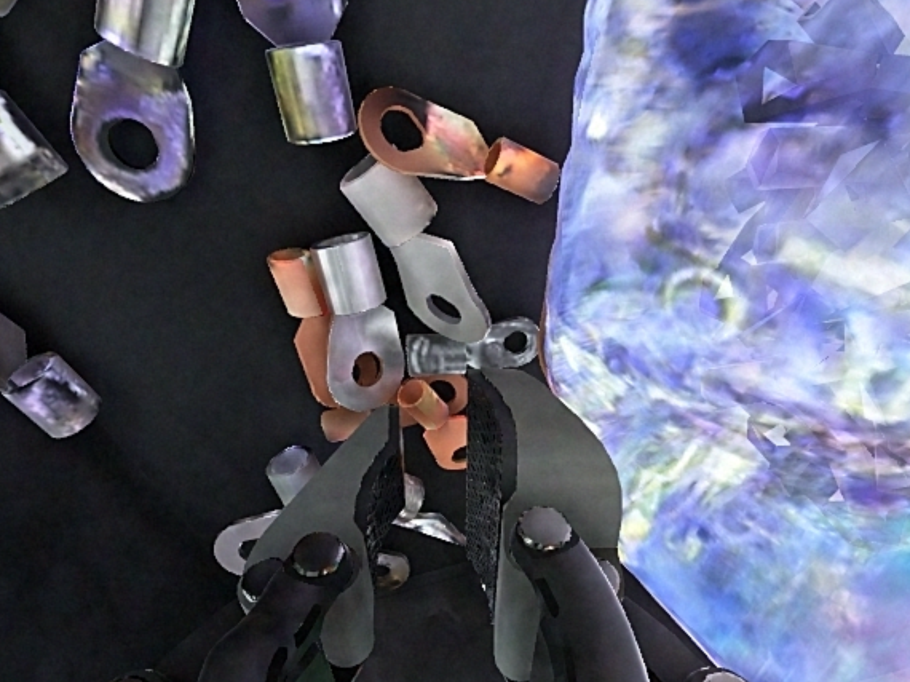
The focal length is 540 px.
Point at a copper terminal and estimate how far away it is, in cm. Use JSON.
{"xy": [433, 417], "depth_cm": 13.8}
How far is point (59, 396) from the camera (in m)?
0.121
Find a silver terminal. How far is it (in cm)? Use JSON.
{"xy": [125, 85], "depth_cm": 9.8}
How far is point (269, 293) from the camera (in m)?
0.128
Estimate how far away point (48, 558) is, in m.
0.124
